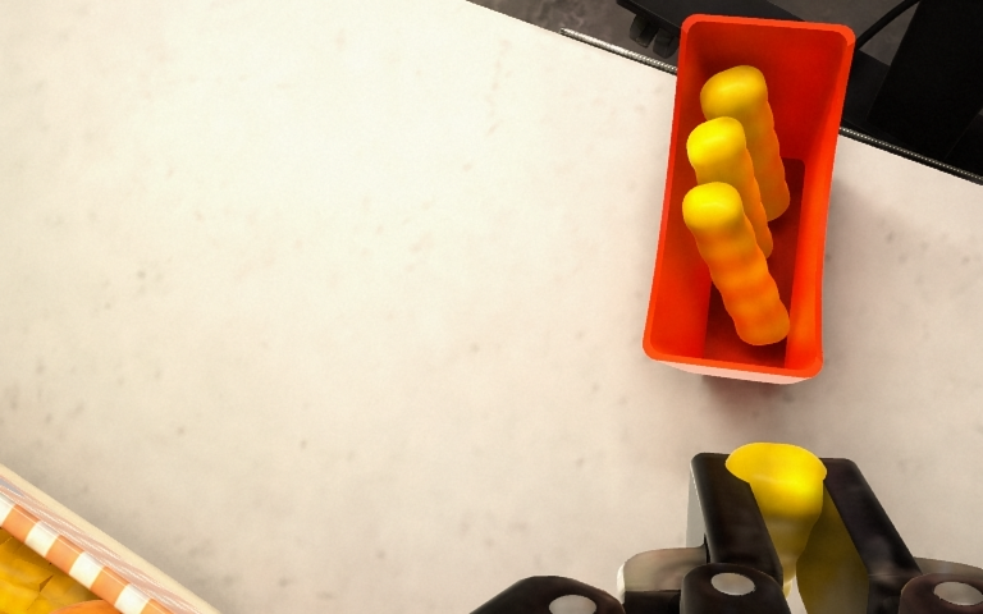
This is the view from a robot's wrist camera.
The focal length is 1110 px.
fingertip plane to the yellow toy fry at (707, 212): 3.4 inches
